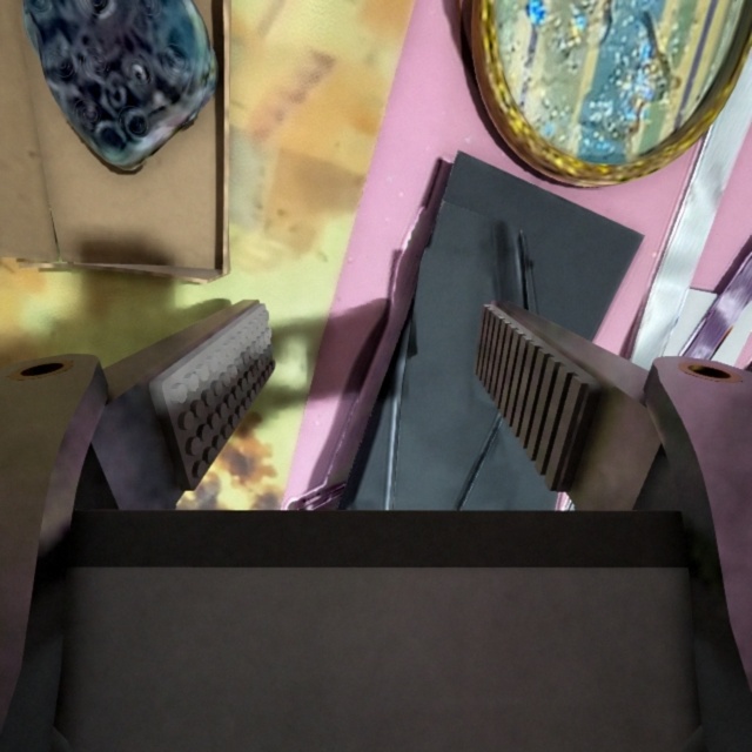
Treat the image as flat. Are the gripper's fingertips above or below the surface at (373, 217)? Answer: below
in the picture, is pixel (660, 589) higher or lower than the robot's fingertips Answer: lower
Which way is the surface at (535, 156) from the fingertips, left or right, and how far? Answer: right 65 mm
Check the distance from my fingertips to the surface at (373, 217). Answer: 68 mm
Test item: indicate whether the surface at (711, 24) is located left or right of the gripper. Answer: right
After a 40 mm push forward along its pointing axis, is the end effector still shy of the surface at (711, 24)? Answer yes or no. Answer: yes
